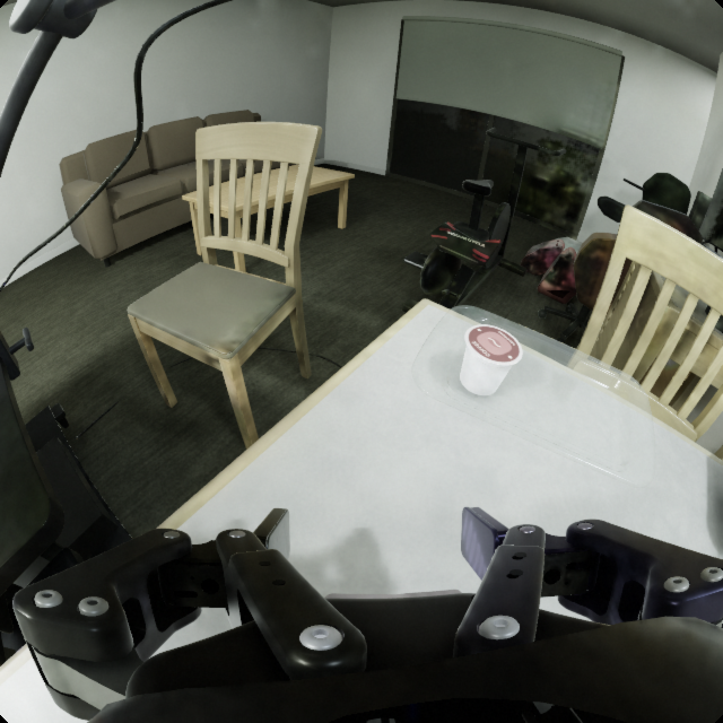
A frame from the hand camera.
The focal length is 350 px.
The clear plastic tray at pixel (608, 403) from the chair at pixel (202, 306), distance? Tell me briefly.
About 927 mm apart.

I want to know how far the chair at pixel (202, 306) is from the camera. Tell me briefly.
I'd estimate 882 mm.

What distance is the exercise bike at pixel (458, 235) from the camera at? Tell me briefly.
1350 mm or so.

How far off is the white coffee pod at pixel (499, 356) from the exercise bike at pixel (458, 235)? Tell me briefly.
Best guess: 1247 mm.

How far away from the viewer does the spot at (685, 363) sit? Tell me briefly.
Somewhere near 506 mm.

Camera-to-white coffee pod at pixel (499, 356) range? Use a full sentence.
The camera is 256 mm from the white coffee pod at pixel (499, 356).

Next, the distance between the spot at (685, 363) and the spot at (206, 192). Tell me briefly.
Estimated: 1360 mm.

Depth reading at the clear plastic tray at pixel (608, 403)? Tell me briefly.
287 mm or so.

